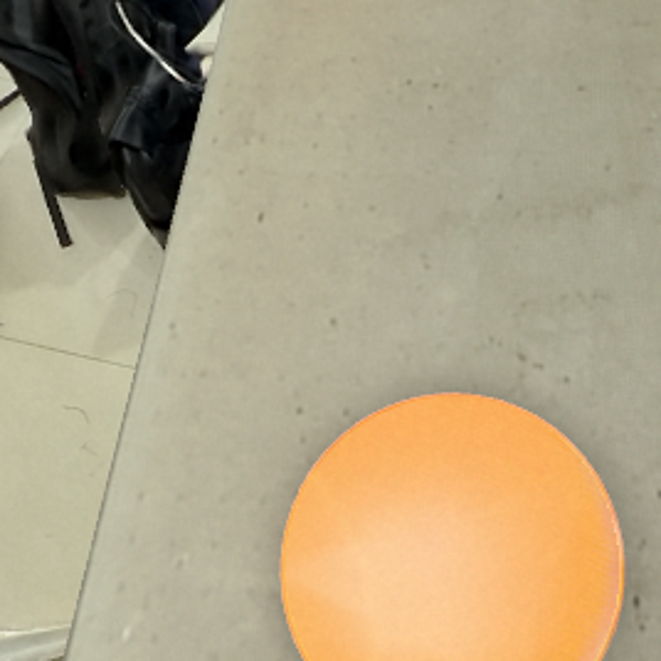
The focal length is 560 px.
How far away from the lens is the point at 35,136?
144.5 cm

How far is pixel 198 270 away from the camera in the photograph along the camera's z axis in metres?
0.205

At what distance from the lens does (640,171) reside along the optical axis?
189mm

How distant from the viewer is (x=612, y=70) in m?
0.210

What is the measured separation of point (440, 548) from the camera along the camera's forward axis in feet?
0.444

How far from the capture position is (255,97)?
23.3 cm

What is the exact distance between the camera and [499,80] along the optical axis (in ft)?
0.712

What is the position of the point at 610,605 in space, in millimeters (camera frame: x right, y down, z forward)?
(71, 69, 120)

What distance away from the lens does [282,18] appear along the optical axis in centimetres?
24.8

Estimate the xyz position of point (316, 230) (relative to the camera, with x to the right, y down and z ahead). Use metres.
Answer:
(0.001, -0.030, 0.203)

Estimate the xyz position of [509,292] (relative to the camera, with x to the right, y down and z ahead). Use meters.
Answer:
(0.061, -0.011, 0.179)

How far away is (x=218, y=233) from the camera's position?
0.210 metres
